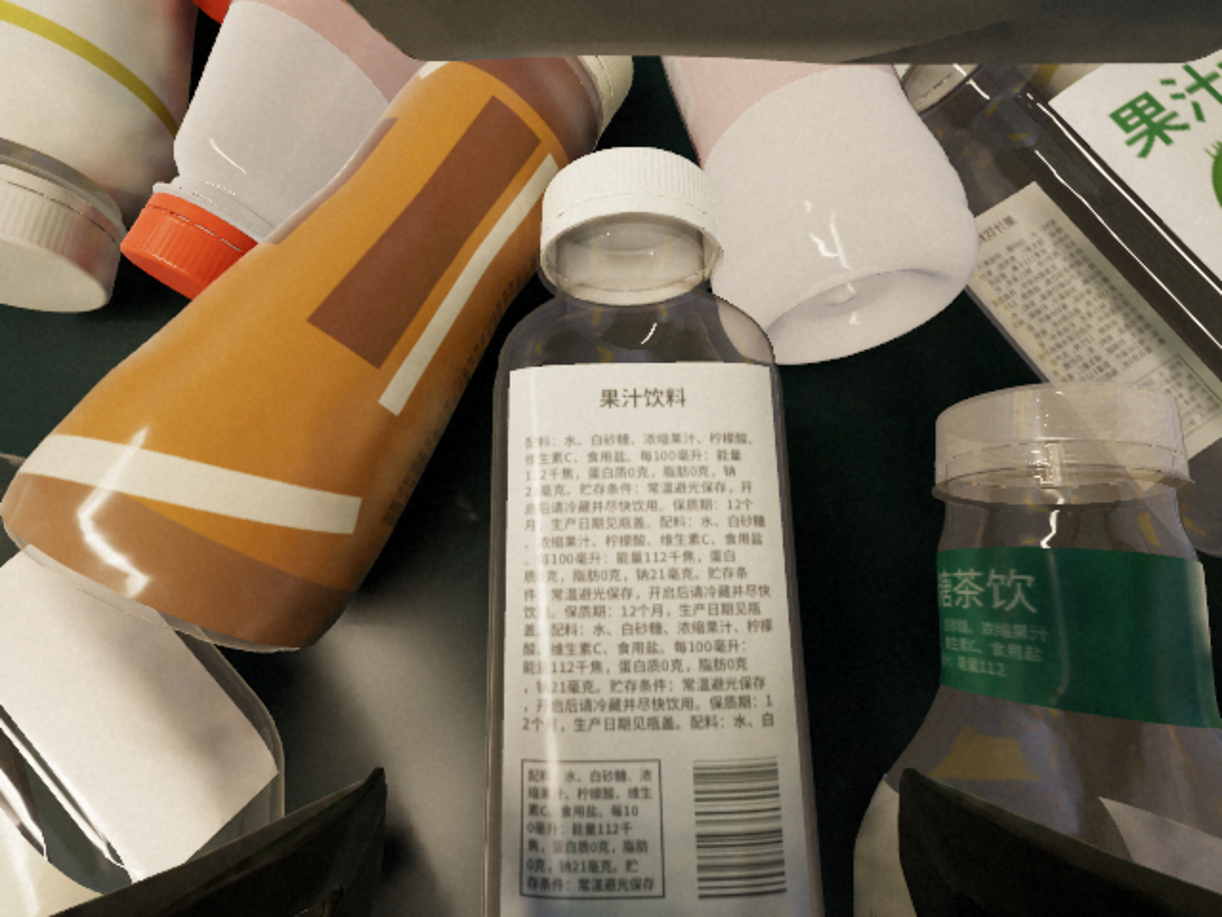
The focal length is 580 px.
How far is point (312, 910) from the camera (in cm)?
7.1
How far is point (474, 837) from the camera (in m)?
0.13
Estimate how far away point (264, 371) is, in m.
0.10
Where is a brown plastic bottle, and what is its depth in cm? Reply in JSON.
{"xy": [207, 528], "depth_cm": 9.3}
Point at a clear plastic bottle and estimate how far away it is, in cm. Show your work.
Position in the image: (659, 575)
Opposite edges: (488, 564), (796, 564)
Size in pixels = 796 − 488 = 308 px
Real size ≈ 5.1 cm
Depth = focal length × real size / size in pixels = 580 × 5.1 / 308 = 9.6 cm
